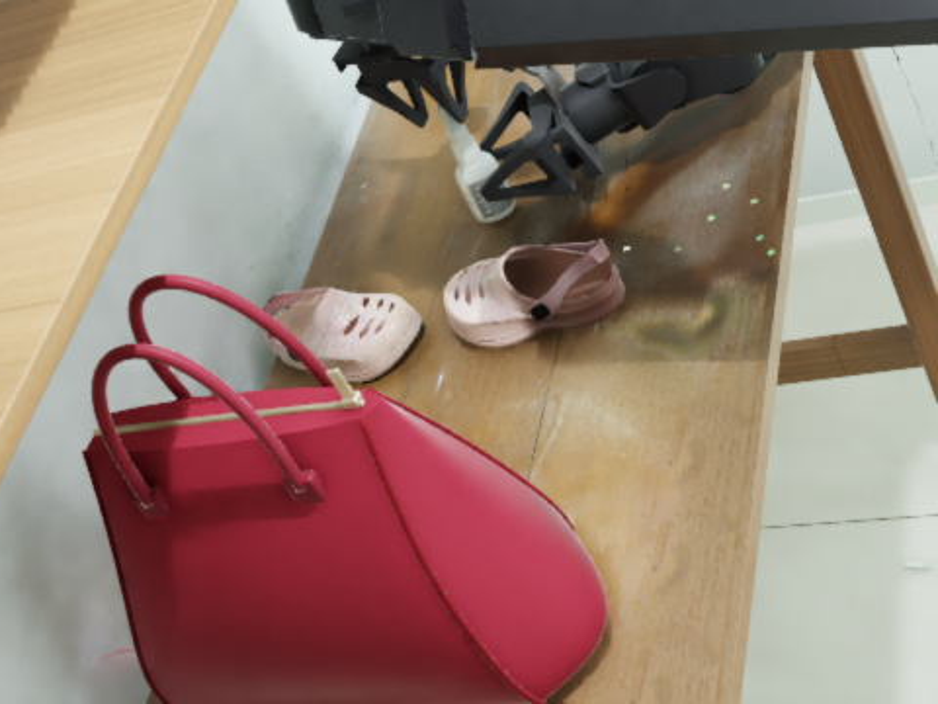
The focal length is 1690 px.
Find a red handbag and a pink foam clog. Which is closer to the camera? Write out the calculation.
Red handbag: at (468, 605), depth ≈ 107.4 cm
Pink foam clog: at (511, 290), depth ≈ 136.6 cm
Compare the depths: 107.4 < 136.6
Closer to the camera: red handbag
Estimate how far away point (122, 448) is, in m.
1.086
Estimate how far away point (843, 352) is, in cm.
209.3
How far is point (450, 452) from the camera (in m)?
1.080
